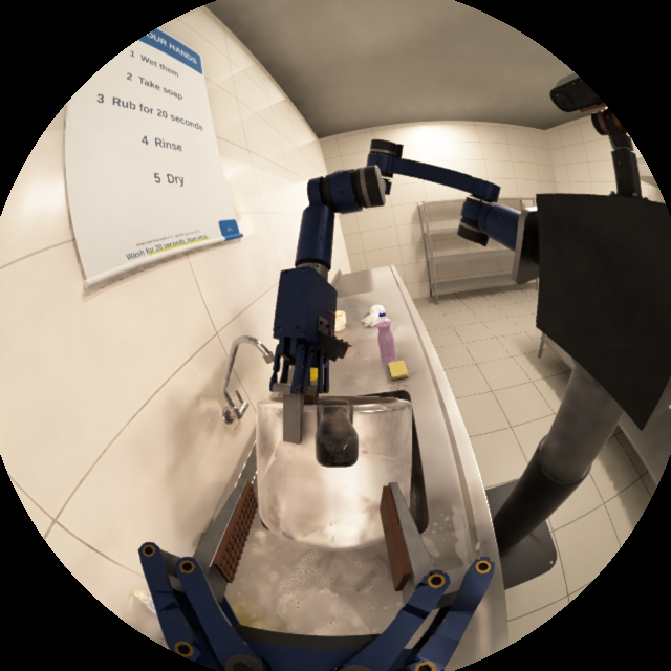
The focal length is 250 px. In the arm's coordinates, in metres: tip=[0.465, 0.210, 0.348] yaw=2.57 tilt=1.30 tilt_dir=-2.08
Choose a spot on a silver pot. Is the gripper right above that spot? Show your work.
Silver pot: pixel (301, 492)
Going straight down, the gripper lands at: (382, 578)
Offset right in the picture ~ -0.061 m
Offset up in the picture ~ 0.069 m
Picture right, in the arm's axes = (cos(yaw), sin(yaw)) = (cos(2.57), sin(2.57)) = (-0.841, 0.541)
Picture up, in the arm's axes = (-sin(yaw), cos(yaw)) = (-0.541, -0.841)
Move = offset right * picture right + offset up * picture up = -0.061 * (-0.841, 0.541) + 0.069 * (-0.541, -0.841) = (0.014, -0.091) m
Target = tip + move = (0.465, 0.210) + (0.014, -0.091) = (0.479, 0.119) m
Length of the move = sqrt(0.014**2 + (-0.091)**2) = 0.092 m
Lined up (within 0.02 m)? 0.092 >= 0.02, so no
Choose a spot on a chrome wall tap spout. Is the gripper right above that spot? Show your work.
Chrome wall tap spout: pixel (236, 343)
Going straight down, the gripper lands at: (382, 578)
Offset right in the picture ~ -0.201 m
Offset up in the picture ~ 0.337 m
Picture right, in the arm's axes = (cos(yaw), sin(yaw)) = (cos(2.57), sin(2.57)) = (-0.841, 0.541)
Picture up, in the arm's axes = (-sin(yaw), cos(yaw)) = (-0.541, -0.841)
Move = offset right * picture right + offset up * picture up = -0.201 * (-0.841, 0.541) + 0.337 * (-0.541, -0.841) = (-0.013, -0.392) m
Target = tip + move = (0.465, 0.210) + (-0.013, -0.392) = (0.452, -0.182) m
Length of the move = sqrt((-0.013)**2 + (-0.392)**2) = 0.392 m
Lined up (within 0.02 m)? 0.392 >= 0.02, so no
